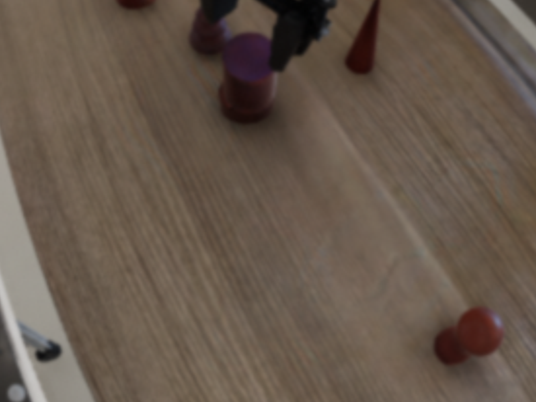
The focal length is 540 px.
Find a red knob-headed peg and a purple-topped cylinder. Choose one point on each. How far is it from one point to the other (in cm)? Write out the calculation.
Red knob-headed peg: at (462, 336), depth ~ 27.5 cm
Purple-topped cylinder: at (246, 92), depth ~ 35.1 cm
Gap in the image plane ~ 18.8 cm
Depth gap = 35.1 - 27.5 = 7.6 cm
Distance = sqrt(gap in the image plane**2 + depth gap**2) = sqrt(18.8**2 + 7.6**2) = 20.3 cm
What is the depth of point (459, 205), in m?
0.372
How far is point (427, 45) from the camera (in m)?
0.445
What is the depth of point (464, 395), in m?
0.306
